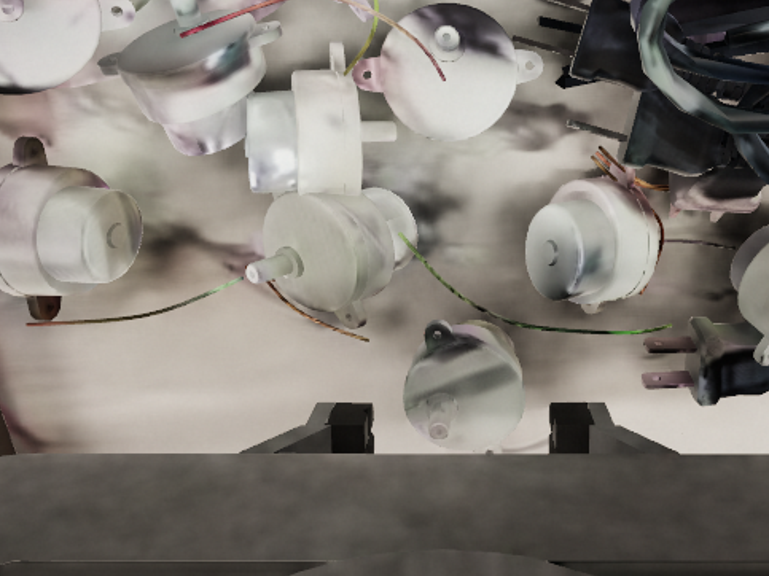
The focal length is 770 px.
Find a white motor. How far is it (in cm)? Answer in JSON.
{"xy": [460, 390], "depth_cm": 21.3}
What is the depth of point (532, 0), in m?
0.21
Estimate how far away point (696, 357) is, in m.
0.22
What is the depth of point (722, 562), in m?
0.12
